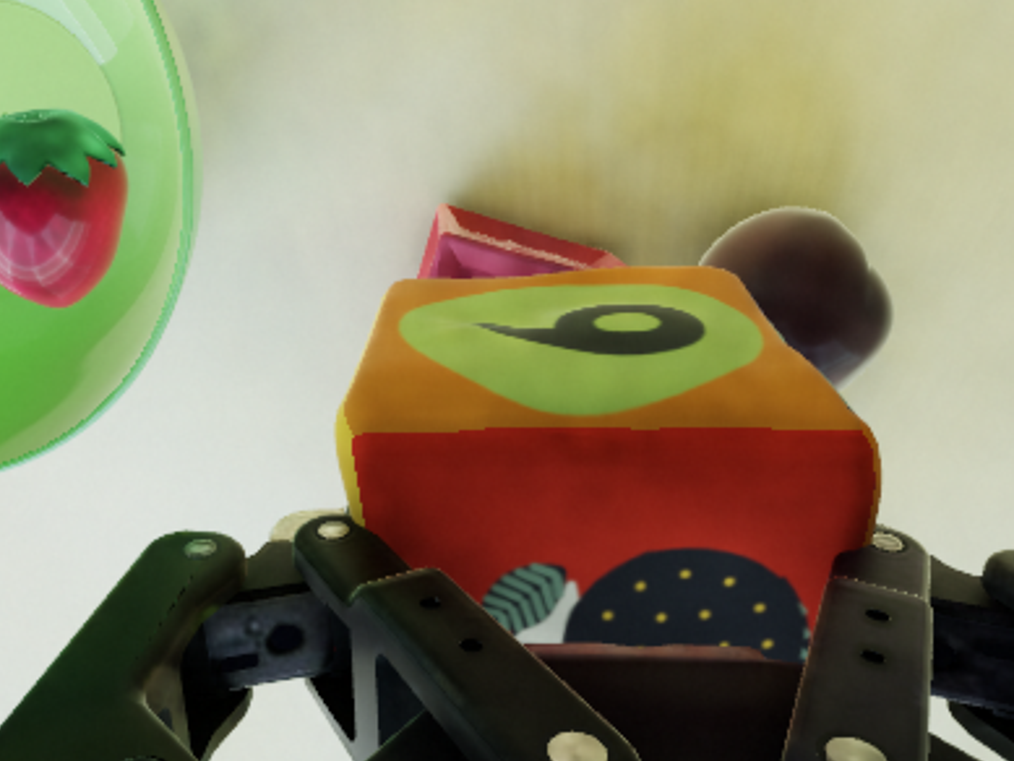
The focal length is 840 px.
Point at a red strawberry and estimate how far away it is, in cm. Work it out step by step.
Location: (53, 178)
Endpoints: (40, 109), (40, 304)
Size in the image = 304 - 109 = 195 px
True size ~ 5.0 cm
Distance = focal length * true size / size in the image = 840 * 5.0 / 195 = 21.5 cm
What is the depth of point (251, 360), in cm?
27.0
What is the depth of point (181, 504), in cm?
29.0
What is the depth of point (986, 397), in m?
0.27
